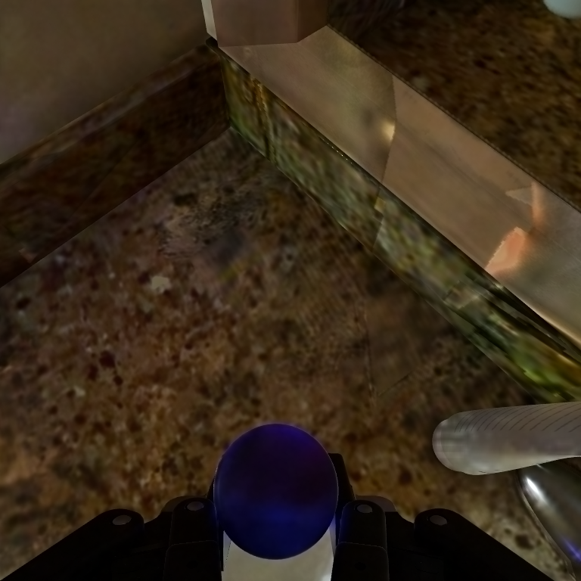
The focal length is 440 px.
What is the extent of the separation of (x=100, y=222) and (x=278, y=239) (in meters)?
0.149

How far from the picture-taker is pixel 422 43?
213 millimetres

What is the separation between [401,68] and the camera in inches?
9.16

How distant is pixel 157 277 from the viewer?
34.9 cm

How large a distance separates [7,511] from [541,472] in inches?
13.79

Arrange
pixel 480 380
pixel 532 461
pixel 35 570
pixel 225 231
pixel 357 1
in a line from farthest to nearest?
pixel 225 231
pixel 480 380
pixel 357 1
pixel 532 461
pixel 35 570

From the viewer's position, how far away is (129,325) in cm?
33.4

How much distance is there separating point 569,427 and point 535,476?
0.515ft

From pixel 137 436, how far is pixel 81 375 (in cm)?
6.2

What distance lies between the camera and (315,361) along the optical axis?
0.325 metres

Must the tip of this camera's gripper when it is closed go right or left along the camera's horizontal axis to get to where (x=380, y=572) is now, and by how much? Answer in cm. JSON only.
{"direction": "right", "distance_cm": 2.2}

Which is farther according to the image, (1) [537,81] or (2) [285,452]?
(1) [537,81]

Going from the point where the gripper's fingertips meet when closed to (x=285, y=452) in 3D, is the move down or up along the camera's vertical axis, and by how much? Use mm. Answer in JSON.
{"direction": "up", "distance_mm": 27}

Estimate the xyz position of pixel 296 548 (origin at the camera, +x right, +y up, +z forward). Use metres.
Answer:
(0.001, -0.067, 0.113)

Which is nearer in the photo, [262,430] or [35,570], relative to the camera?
[35,570]

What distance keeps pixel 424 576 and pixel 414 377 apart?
0.217 metres

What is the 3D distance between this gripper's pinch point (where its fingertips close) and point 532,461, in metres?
0.100

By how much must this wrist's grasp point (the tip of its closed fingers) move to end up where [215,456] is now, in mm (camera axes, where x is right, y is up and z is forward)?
(-48, -42, 132)

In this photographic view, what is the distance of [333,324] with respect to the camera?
33.6cm

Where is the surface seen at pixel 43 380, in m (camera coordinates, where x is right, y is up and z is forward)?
(-0.179, -0.066, 0.318)

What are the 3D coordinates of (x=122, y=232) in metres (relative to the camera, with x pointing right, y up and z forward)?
(-0.139, 0.048, 0.364)

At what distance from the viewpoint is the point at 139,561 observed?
0.112 m

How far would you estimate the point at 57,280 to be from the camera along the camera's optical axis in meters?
0.347

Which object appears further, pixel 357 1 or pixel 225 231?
pixel 225 231

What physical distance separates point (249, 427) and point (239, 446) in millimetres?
193

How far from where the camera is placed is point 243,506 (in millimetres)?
117

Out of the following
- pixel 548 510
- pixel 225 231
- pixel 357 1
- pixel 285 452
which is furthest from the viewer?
pixel 225 231
